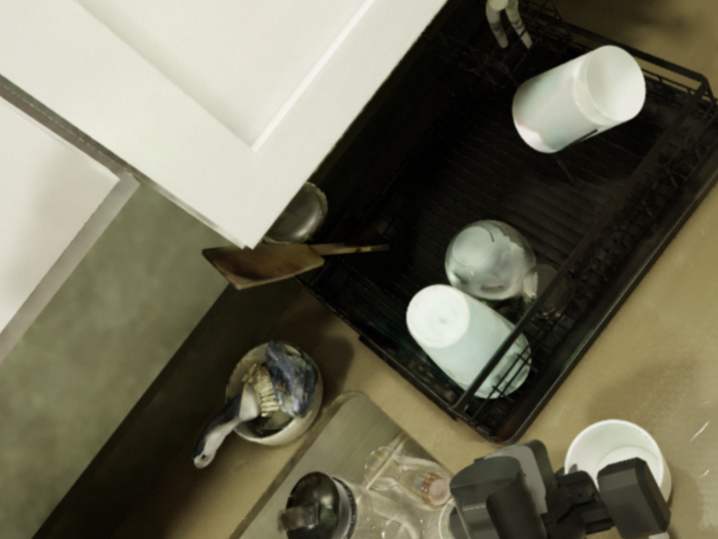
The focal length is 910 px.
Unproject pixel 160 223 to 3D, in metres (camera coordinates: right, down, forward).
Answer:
(-0.228, -0.053, 1.047)

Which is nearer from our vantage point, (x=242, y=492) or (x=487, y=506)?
(x=487, y=506)

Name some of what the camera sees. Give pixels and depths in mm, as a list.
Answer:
- brown wooden spatula (278, 260): 973 mm
- scrub brush (215, 426): 1117 mm
- black dish rack (646, 195): 1013 mm
- white cup (569, 88): 889 mm

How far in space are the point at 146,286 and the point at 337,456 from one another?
0.34 m

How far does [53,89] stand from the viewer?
51.8 cm

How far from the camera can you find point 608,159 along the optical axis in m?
1.06

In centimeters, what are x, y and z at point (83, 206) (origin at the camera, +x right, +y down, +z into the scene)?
(-17.2, -3.9, 56.8)

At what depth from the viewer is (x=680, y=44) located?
1076mm

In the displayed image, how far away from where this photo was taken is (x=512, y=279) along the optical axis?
1.00m

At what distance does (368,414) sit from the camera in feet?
3.94

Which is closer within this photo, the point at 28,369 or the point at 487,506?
the point at 487,506

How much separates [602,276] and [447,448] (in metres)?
0.26

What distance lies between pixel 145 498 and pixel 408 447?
1.184 feet

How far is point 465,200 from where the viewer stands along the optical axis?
1.14 m

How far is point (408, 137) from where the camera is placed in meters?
1.21

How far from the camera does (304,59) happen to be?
2.062 feet

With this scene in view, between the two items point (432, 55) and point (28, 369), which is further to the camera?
point (432, 55)

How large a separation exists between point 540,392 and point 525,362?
0.182 ft
